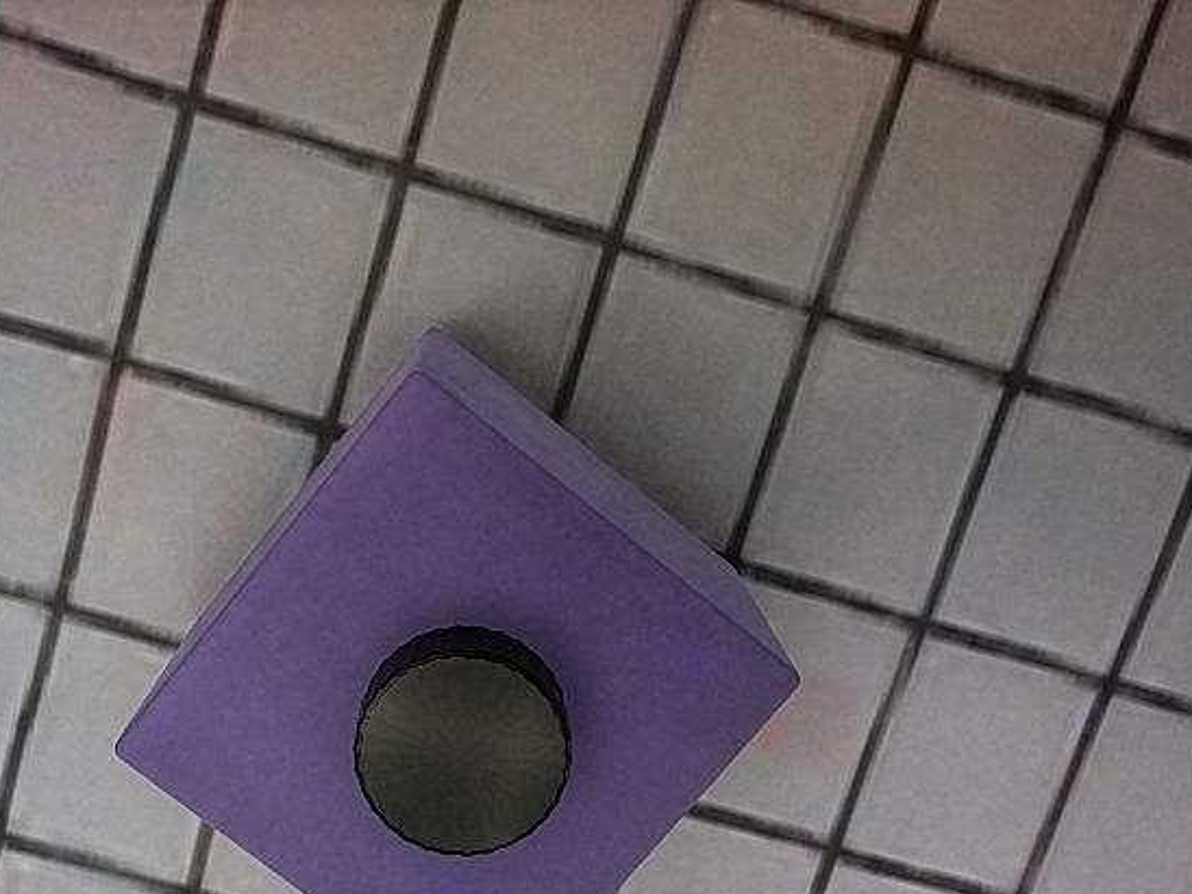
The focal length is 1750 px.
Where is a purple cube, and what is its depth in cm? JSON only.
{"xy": [488, 464], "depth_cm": 24.1}
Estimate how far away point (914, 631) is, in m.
0.321
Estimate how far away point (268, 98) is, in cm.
29.7
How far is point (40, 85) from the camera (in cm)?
29.7
